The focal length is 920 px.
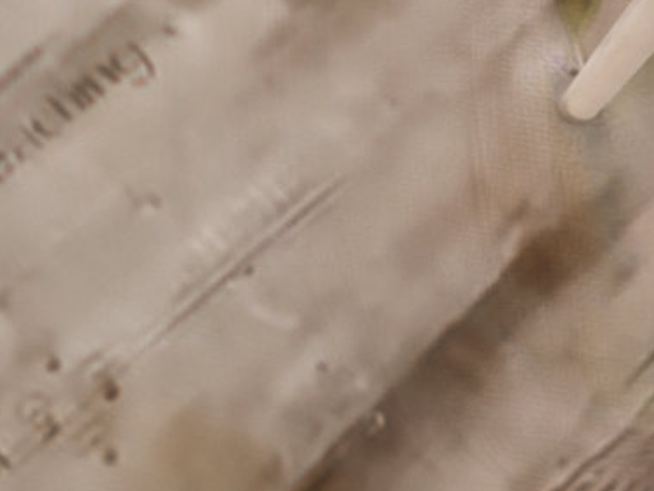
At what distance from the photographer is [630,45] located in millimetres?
533

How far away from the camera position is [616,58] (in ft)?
1.791

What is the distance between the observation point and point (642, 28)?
51.9 cm

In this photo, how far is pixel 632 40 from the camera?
529mm
